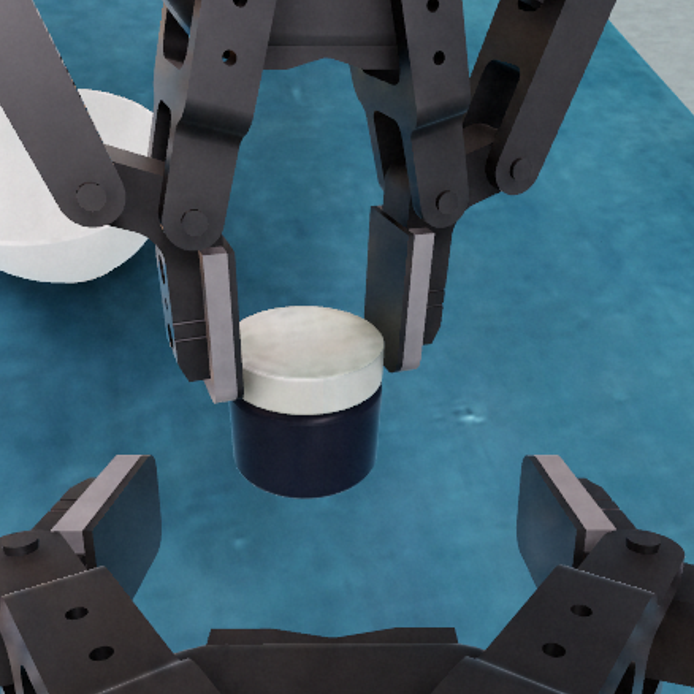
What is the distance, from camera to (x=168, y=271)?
0.15m

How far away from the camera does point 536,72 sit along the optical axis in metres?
0.15

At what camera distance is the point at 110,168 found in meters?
0.13

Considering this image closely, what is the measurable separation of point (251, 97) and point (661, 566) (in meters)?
0.10

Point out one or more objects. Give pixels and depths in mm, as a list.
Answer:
- small jar (282,471): 176 mm

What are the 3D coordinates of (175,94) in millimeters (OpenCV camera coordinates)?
(-31, -45, 136)

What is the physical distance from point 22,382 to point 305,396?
0.685ft

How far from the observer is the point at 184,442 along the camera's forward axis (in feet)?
1.00

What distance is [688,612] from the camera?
97 mm

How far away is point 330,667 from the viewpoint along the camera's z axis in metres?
0.08

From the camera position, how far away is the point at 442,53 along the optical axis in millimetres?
141

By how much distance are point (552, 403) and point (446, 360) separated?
5.3cm

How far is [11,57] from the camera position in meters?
0.12

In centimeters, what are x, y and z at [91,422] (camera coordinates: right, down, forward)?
(-11.0, 3.5, 31.1)

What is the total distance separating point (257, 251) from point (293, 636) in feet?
1.03

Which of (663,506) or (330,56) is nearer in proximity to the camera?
(330,56)
